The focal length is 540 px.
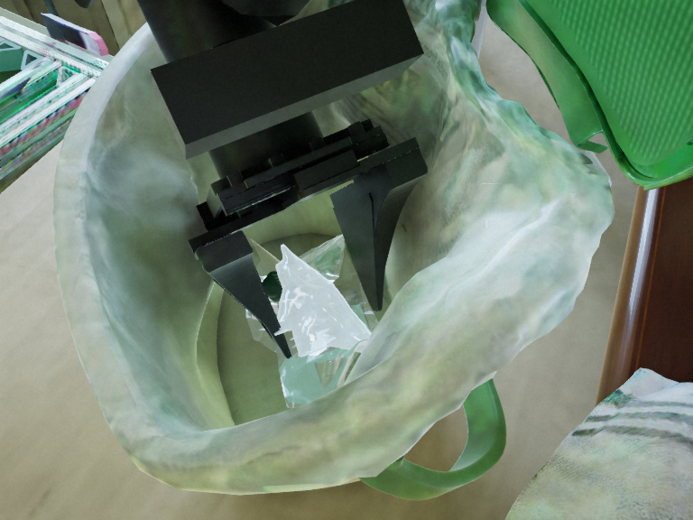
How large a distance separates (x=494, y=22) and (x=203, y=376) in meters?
0.26

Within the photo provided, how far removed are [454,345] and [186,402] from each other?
11.4cm

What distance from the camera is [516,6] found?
0.780 ft

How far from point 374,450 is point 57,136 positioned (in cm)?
73.8

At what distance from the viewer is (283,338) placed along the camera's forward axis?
0.30m

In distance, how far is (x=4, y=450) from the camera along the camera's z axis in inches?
14.56

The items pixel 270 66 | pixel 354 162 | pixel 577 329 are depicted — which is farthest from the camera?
pixel 577 329

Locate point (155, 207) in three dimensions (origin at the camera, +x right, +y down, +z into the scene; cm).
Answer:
(-9.5, -2.6, 26.7)

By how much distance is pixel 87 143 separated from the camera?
0.25 m

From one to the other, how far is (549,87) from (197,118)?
0.15 metres

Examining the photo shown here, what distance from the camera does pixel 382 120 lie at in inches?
11.60

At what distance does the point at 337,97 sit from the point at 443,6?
10.1 centimetres

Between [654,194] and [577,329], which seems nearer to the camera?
[654,194]

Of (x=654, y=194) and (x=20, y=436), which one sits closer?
(x=654, y=194)

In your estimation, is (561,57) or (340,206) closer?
(561,57)

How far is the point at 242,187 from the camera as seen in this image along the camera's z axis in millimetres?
227

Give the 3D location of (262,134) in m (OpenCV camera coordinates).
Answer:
(-0.038, -0.057, 0.245)

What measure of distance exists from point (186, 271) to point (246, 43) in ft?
0.47

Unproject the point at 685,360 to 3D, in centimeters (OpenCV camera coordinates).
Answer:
(14.8, 4.4, 23.5)

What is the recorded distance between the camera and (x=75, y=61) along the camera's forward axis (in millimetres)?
778

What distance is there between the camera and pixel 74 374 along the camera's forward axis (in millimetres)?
403

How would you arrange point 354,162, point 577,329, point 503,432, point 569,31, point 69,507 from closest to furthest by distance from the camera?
1. point 569,31
2. point 354,162
3. point 503,432
4. point 69,507
5. point 577,329

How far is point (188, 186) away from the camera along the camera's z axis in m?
0.29
